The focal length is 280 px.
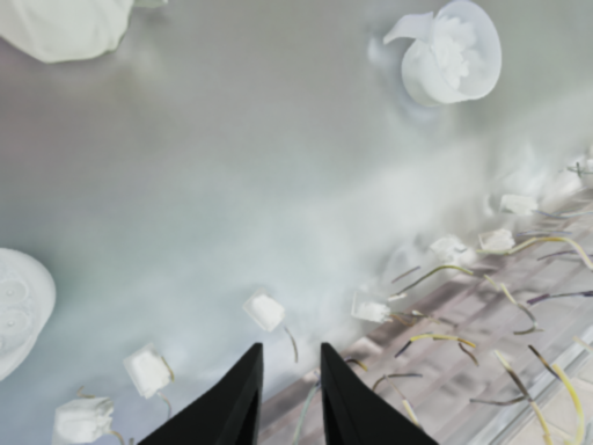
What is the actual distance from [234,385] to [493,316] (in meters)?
0.294

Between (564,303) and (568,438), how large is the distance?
12.2cm

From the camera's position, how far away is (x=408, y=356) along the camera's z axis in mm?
265

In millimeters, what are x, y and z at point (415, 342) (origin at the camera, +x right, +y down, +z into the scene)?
(117, 119, 279)

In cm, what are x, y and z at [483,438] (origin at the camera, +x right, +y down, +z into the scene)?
(12.1, 14.0, 18.2)

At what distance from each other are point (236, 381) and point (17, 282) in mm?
199

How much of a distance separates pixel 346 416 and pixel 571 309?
30.0cm

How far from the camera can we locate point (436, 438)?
0.195 meters

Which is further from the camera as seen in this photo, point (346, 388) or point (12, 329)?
point (12, 329)

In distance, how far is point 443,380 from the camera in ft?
0.776

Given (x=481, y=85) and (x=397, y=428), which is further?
(x=481, y=85)

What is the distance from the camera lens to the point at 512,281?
0.314m

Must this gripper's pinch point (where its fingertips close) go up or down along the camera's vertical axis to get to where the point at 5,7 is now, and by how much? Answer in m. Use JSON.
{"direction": "up", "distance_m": 0.183}

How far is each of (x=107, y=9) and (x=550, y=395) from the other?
1.376 feet

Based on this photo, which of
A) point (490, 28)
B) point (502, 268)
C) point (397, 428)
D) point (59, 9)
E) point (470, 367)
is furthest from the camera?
point (502, 268)

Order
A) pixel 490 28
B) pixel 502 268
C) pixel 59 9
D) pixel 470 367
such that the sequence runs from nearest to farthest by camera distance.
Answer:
pixel 59 9 → pixel 470 367 → pixel 490 28 → pixel 502 268

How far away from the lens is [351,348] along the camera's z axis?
0.306 metres

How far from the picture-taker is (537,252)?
0.350m

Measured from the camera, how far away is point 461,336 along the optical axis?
26.4 cm

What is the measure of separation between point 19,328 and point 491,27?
491 millimetres

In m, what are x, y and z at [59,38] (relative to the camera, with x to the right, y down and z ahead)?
(-0.155, -0.120, 0.185)

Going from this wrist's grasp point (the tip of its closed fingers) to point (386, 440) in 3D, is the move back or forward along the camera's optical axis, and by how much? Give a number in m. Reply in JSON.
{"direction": "back", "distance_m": 0.056}

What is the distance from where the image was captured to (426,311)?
1.046ft

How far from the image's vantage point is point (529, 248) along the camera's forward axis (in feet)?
1.201

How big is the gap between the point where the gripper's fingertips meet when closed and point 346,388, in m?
0.041

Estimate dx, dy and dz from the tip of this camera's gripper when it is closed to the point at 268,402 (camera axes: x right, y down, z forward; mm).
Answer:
(-26, 125, 168)

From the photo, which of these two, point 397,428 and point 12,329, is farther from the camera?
point 12,329
